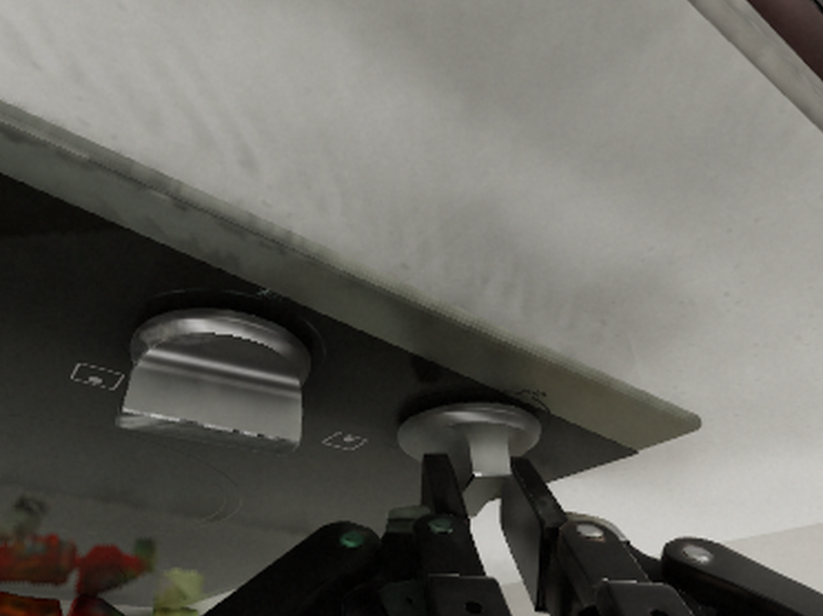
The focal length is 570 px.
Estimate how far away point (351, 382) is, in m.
0.149
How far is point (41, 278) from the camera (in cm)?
11.5
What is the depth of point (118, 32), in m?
0.078
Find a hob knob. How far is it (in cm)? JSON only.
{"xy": [238, 377], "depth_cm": 12.7}
